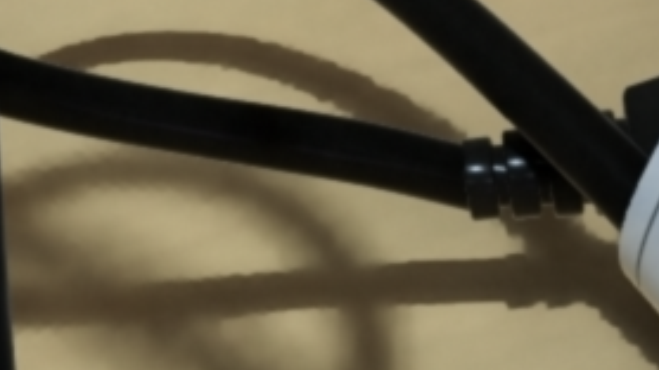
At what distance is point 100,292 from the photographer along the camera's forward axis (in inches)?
9.27

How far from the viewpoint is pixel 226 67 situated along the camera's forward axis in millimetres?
270

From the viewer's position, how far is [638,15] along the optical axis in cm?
26.6

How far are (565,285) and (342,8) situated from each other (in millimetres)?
74

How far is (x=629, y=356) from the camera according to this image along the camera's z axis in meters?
0.215

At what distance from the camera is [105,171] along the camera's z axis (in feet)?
0.836

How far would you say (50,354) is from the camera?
0.747 ft

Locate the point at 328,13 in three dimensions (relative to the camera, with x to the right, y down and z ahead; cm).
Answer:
(0.0, -2.8, 27.8)

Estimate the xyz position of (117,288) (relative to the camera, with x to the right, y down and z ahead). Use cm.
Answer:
(-3.0, 1.5, 23.6)

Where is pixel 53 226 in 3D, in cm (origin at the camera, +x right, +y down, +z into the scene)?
(-4.1, 0.6, 24.7)

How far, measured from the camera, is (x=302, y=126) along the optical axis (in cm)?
19.3

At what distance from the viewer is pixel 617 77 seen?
256 millimetres

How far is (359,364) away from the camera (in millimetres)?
219

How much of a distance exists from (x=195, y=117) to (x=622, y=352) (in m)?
0.065

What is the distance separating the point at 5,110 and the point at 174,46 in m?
0.096
